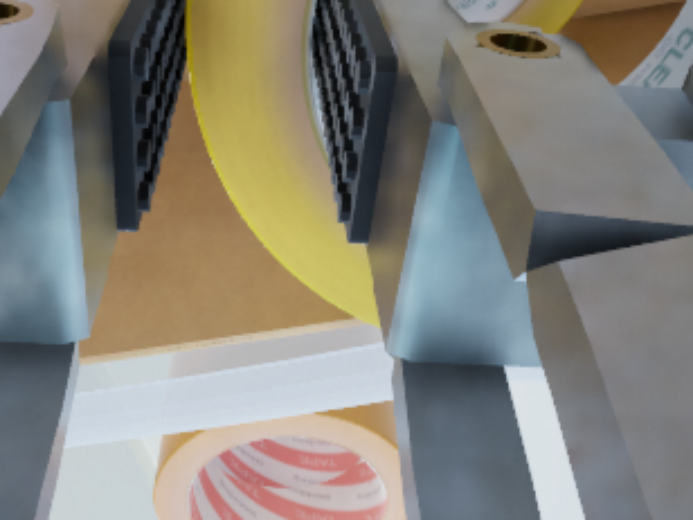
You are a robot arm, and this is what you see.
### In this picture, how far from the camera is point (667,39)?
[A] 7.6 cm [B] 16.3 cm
B

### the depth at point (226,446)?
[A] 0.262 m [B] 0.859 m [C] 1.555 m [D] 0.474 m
A

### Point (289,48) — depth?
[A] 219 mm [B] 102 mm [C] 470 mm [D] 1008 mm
B

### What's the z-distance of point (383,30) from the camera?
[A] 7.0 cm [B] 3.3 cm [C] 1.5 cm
A

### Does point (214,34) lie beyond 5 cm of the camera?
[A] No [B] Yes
B

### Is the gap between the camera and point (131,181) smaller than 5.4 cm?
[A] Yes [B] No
B

